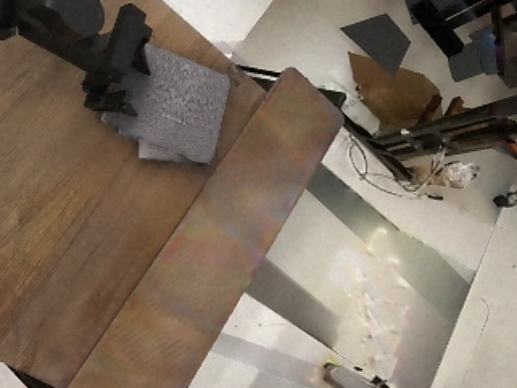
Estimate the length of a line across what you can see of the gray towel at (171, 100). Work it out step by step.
Real size: about 19.4 cm
Edge pixels: (148, 159), (188, 59)
Size in the image = sqrt((188 - 148)^2 + (159 - 59)^2) = 108 px
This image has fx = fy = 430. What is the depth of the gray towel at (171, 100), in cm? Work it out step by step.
Depth = focal length * real size / size in the image = 430 * 19.4 / 108 = 77.2 cm
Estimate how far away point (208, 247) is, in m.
0.654
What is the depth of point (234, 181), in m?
0.681
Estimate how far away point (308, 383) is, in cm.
165.4
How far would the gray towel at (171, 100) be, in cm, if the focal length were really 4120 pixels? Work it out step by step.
Depth = focal length * real size / size in the image = 4120 * 19.4 / 108 = 740.1 cm
